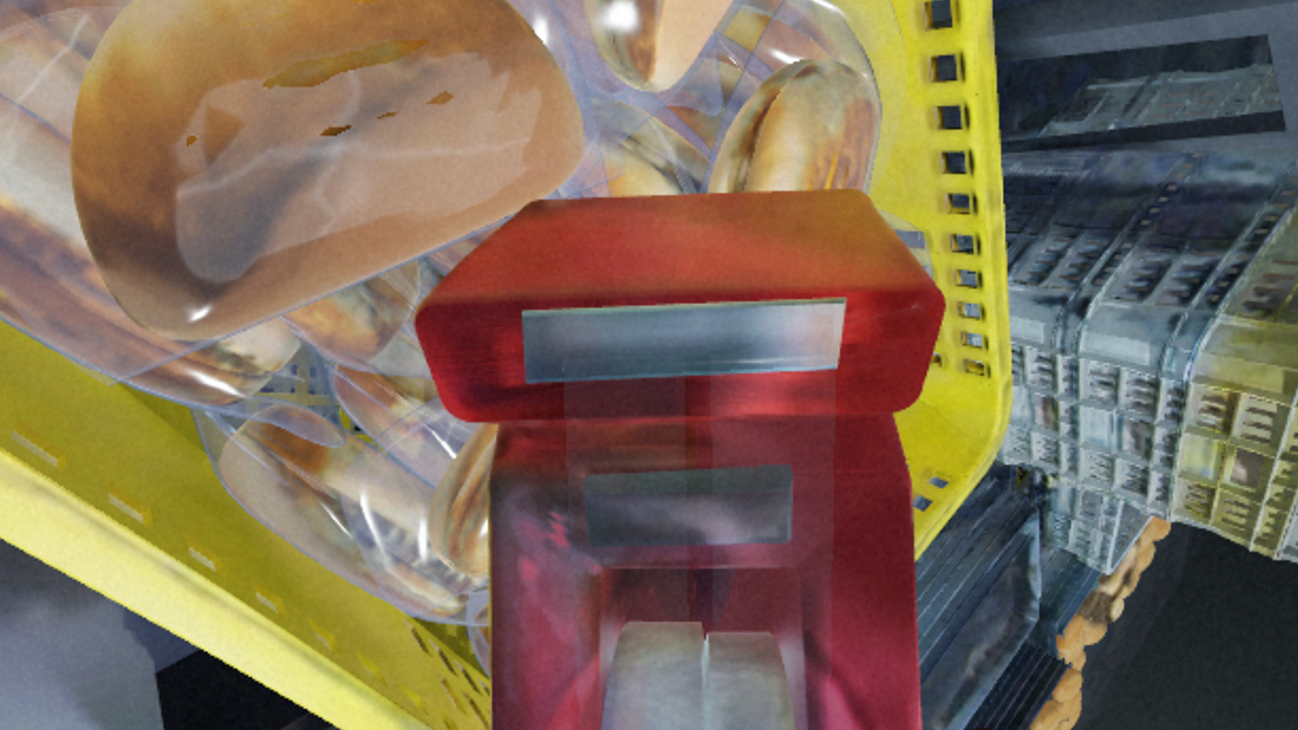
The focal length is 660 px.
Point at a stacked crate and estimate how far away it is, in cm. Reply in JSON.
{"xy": [1226, 427], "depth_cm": 86.3}
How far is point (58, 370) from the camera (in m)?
0.225
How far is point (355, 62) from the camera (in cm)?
17.2
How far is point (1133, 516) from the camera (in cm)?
152.4
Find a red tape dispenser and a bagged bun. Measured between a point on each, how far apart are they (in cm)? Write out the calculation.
Red tape dispenser: pixel (700, 353), depth ≈ 6.2 cm
Bagged bun: pixel (240, 172), depth ≈ 16.4 cm
Gap in the image plane ≈ 12.2 cm
Depth gap = 16.4 - 6.2 = 10.2 cm
Straight-line distance = sqrt(gap in the image plane^2 + depth gap^2) = sqrt(12.2^2 + 10.2^2) = 15.9 cm
